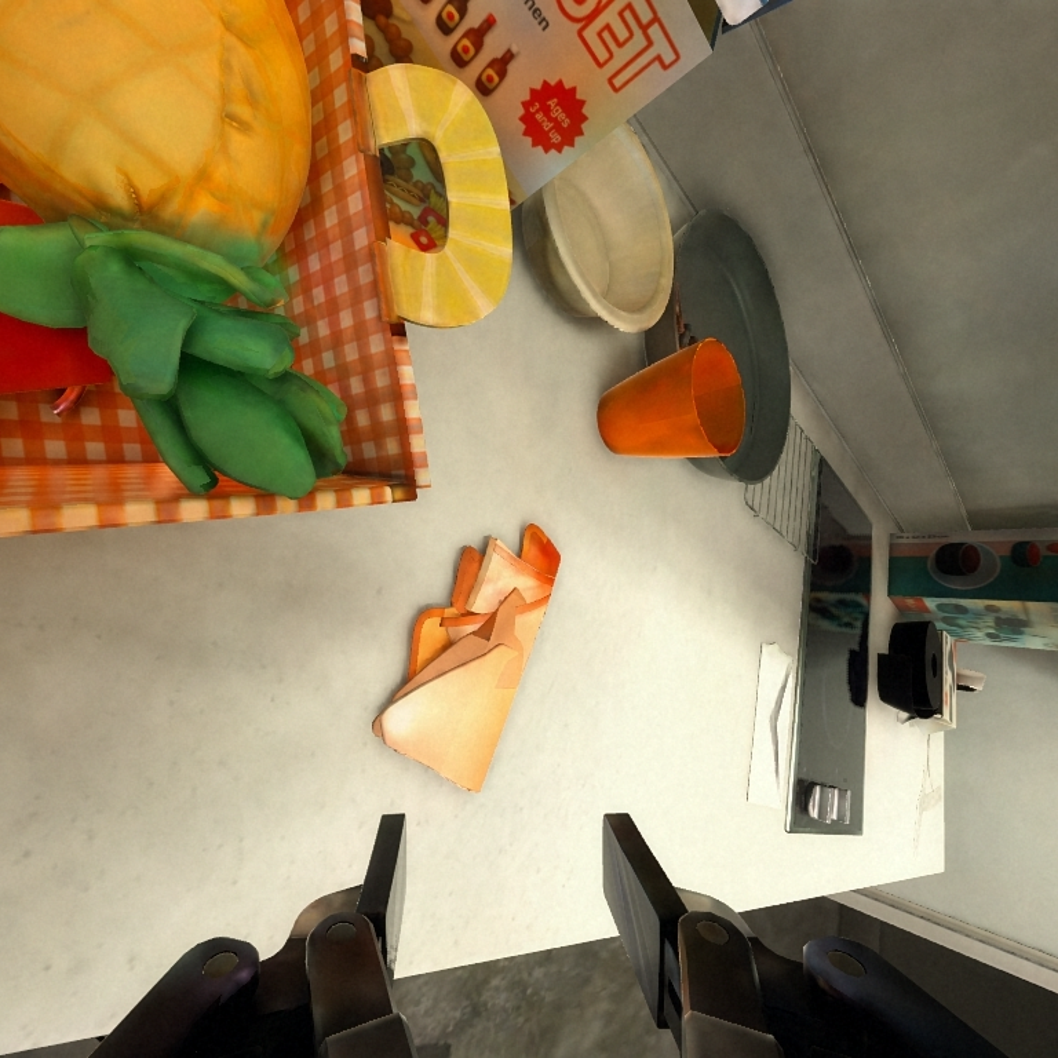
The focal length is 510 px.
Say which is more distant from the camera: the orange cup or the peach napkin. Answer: The orange cup.
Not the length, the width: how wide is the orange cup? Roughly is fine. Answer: About 3 in.
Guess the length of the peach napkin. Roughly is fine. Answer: About 5 in.
